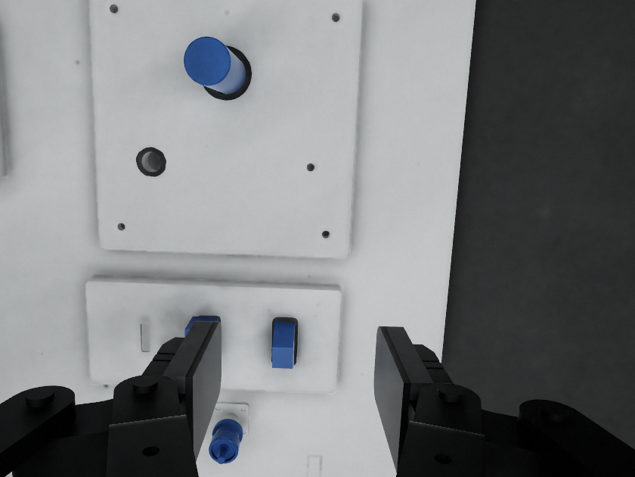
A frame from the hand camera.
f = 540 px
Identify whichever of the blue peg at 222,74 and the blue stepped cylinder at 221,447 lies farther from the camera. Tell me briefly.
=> It's the blue stepped cylinder.
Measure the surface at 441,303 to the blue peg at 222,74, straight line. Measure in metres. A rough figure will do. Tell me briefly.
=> About 0.14 m.
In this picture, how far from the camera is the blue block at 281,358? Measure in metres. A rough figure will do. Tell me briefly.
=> Depth: 0.23 m.
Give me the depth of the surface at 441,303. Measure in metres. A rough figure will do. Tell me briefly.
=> Roughly 0.25 m from the viewpoint.
